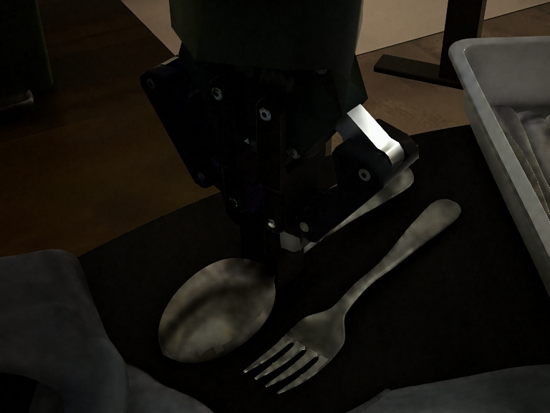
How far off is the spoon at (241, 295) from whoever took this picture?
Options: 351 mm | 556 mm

351 mm

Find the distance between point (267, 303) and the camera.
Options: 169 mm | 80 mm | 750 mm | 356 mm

356 mm

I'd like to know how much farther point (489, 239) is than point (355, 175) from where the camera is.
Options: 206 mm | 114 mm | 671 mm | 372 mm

114 mm

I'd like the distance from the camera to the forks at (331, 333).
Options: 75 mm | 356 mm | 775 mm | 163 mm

356 mm

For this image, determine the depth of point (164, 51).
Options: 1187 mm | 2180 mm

2180 mm

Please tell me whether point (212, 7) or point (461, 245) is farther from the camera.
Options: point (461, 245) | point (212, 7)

point (461, 245)

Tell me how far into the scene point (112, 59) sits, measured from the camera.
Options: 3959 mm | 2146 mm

2146 mm

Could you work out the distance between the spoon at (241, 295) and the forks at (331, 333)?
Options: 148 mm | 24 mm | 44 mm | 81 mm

44 mm

